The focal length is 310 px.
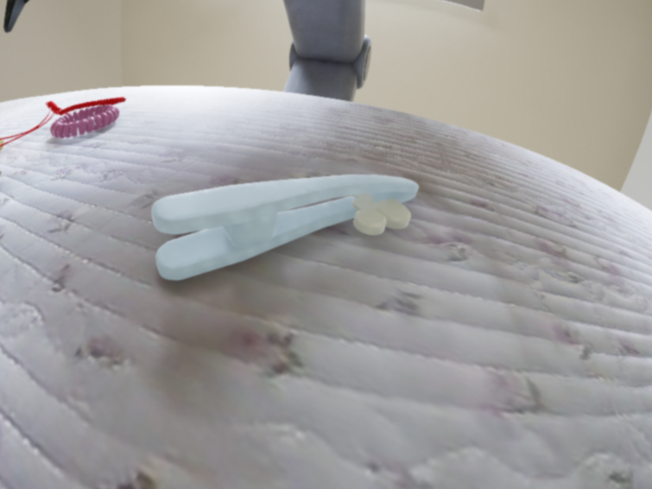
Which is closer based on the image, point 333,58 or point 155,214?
point 155,214

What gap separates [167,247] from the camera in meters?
0.073

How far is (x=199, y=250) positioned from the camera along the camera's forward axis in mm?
74

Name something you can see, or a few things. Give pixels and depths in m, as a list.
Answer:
- purple coil hair tie (105, 116): 0.158 m
- light blue hair clip (252, 230): 0.075 m
- red cord bracelet (118, 99): 0.183 m

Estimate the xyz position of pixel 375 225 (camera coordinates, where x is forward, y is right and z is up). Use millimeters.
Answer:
(92, 15, 6)

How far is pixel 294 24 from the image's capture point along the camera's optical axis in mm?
568

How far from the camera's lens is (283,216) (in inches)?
3.52

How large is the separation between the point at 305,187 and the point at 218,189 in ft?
0.076

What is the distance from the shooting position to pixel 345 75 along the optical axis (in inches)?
26.38

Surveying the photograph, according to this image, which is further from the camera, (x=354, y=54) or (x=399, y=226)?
(x=354, y=54)

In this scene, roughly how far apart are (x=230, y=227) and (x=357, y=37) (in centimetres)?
70.0

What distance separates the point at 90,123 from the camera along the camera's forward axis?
148 millimetres

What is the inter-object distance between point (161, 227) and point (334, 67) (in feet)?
2.429

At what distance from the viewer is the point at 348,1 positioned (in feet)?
1.565

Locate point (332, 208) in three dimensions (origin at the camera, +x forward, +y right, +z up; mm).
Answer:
(96, 2, 11)

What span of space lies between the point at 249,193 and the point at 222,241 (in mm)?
14

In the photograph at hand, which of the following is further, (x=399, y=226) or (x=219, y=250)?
(x=399, y=226)

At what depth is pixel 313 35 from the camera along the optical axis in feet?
1.947
